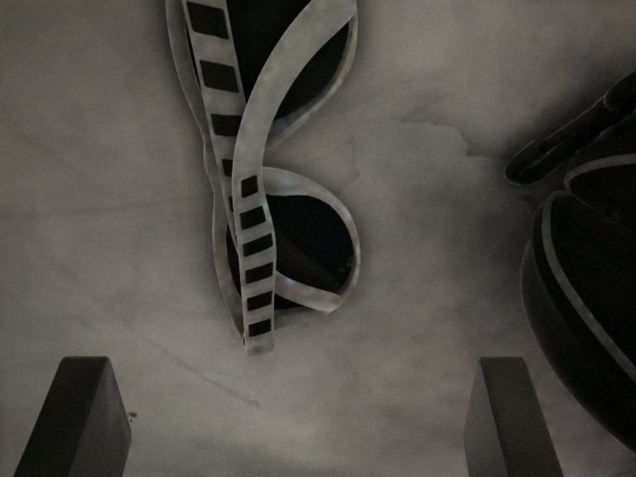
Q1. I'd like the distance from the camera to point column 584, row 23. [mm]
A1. About 166 millimetres.

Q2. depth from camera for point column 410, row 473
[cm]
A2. It's about 29.2 centimetres away.

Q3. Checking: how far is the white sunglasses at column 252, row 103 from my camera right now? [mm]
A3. It's 134 millimetres away.

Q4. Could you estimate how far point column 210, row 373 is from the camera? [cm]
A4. Roughly 23.4 centimetres.

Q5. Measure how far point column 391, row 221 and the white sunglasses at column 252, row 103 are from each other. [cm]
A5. Somewhere around 7.8 centimetres.

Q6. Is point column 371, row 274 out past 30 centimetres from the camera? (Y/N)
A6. N

